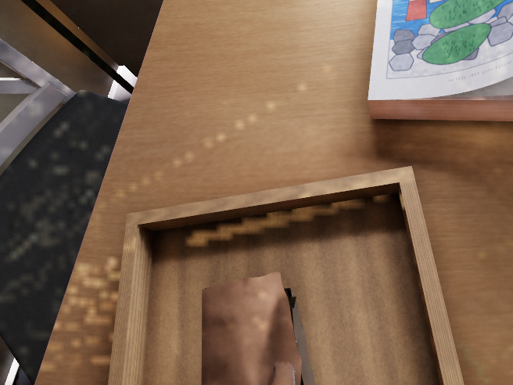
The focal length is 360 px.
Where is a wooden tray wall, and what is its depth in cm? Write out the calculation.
Location: (126, 342)
Edges: (111, 346), (144, 348)
Size in the image = sqrt((144 - 111)**2 + (348 - 346)**2) = 33 px
Actual size ~ 1.8 cm
Depth = focal length * actual size / size in the image = 360 * 1.8 / 33 = 19.6 cm
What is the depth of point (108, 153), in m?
0.590
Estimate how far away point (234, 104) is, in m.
0.263
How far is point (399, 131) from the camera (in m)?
0.225
